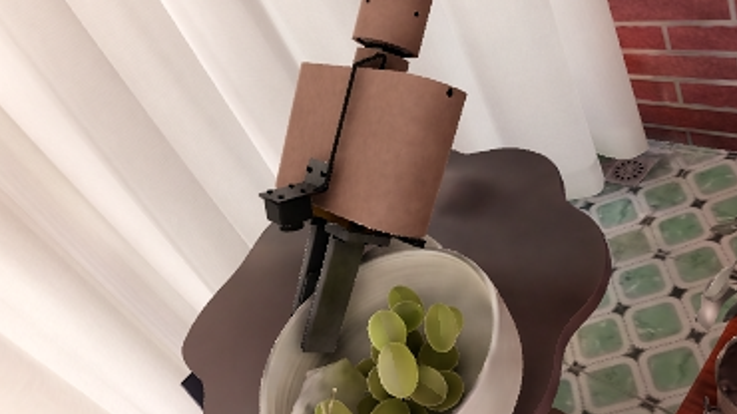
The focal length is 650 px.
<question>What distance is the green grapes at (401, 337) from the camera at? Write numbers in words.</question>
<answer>Three hundred seventy-four millimetres.</answer>
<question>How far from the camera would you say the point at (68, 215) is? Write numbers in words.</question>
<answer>Seven hundred sixteen millimetres.</answer>
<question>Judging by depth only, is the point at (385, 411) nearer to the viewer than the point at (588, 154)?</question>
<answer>Yes.</answer>
